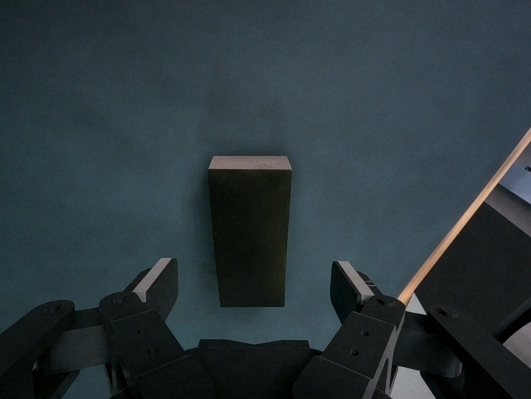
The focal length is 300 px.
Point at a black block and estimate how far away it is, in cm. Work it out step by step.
Location: (244, 203)
Endpoints: (212, 231), (288, 231)
Size in the image = 288 - 212 = 76 px
True size: about 4.7 cm
Distance = focal length * true size / size in the image = 300 * 4.7 / 76 = 18.6 cm
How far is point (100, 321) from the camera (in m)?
0.10
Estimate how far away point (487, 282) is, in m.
0.29
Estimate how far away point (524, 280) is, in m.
0.26
